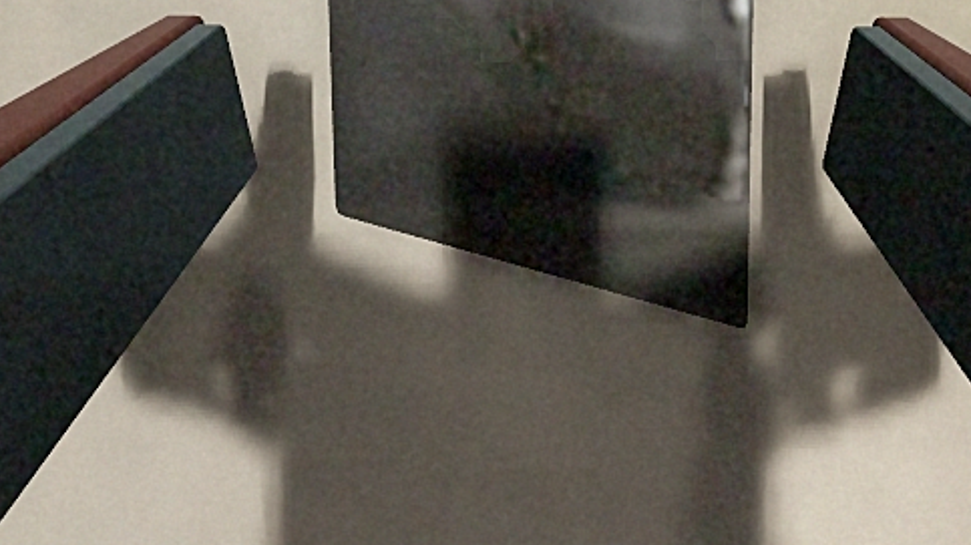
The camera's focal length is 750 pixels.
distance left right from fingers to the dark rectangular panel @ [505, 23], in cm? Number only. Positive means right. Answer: -0.6
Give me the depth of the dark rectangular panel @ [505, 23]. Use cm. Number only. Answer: 12.8
